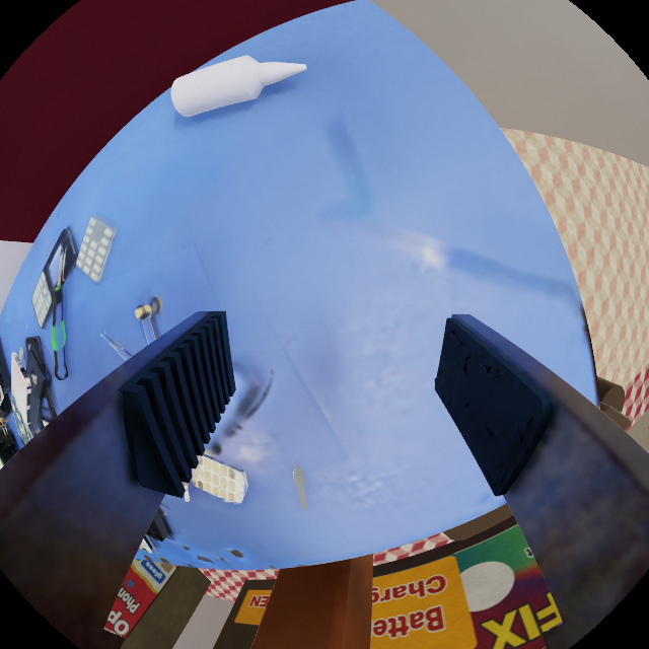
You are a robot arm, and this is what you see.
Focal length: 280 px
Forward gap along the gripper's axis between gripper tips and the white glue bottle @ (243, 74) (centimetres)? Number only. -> 9.4
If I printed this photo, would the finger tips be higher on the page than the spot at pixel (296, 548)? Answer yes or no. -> yes
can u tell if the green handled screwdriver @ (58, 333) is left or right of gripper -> left
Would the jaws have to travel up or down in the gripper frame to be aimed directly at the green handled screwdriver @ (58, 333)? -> down
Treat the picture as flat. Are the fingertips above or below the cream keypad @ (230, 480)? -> above
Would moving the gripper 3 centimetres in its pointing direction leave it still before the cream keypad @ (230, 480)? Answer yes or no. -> yes
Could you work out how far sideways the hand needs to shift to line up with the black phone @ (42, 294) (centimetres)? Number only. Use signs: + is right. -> -31.0
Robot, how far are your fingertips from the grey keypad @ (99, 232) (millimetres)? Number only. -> 232
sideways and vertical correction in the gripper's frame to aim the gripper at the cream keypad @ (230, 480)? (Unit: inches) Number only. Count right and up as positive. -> -2.9, -5.3
